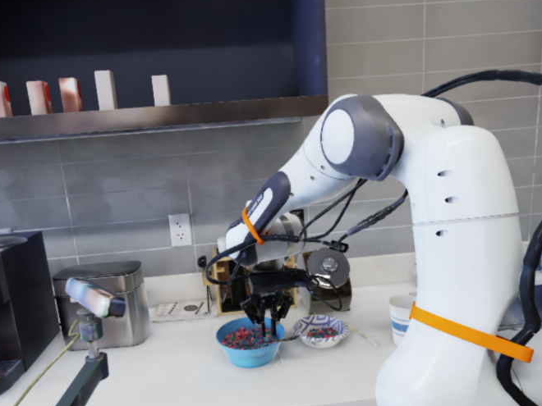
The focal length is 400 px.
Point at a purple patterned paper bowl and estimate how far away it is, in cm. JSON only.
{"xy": [310, 321], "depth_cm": 114.3}
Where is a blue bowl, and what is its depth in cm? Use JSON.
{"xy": [253, 362], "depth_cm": 96.3}
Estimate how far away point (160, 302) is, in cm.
137.8
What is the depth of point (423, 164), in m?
0.454
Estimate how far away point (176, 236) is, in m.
1.350
